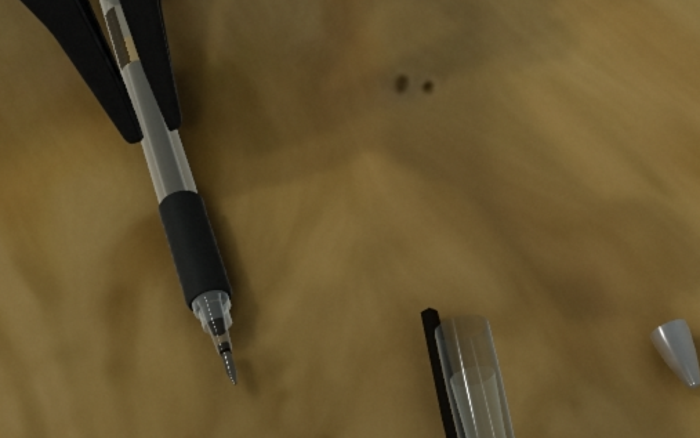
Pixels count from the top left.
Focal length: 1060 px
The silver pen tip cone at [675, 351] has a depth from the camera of 23 cm.
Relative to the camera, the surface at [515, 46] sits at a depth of 29 cm.
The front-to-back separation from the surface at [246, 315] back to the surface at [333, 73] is 4 cm.
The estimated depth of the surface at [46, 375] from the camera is 25 cm.
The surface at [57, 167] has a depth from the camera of 29 cm.
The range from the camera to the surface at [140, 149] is 29 cm.
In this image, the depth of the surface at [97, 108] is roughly 30 cm.
